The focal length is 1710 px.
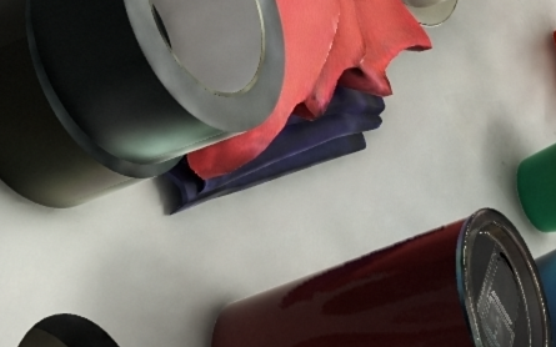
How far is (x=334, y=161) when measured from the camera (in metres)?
0.990

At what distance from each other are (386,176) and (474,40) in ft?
0.637

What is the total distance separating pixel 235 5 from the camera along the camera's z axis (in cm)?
77.4

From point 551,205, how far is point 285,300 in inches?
15.15

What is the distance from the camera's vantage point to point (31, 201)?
0.764 m

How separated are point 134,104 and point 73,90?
0.028 metres

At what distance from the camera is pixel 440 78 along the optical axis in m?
1.131

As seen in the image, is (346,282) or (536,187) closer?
(346,282)

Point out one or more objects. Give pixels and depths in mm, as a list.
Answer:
- black cylinder (219,74): 771 mm

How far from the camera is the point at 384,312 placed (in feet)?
2.552

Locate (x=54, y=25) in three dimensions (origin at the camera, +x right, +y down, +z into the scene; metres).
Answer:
(-0.093, -0.062, 0.709)

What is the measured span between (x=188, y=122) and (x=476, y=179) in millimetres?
456

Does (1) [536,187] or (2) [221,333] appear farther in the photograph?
(1) [536,187]

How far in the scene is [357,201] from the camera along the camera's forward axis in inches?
39.33

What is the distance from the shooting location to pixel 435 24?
1.098 m

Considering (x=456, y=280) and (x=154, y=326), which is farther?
(x=154, y=326)

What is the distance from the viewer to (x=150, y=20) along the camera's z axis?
69.8 centimetres

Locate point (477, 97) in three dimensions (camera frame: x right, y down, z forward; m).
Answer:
(0.136, -0.051, 1.169)
